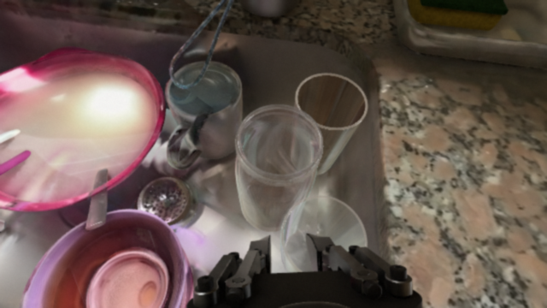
(1) The clear jar at (286,159) to the pink basin at (113,108), how far? Round it. Say it as you would aloud.
Solution: twenty centimetres
(2) What's the z-distance of the clear jar at (286,159) from the camera? Round it. Say it as you would aloud.
Solution: thirty centimetres
(3) The pink basin at (113,108) or the grey utensil at (98,216): which one is farther away from the camera?
Solution: the pink basin
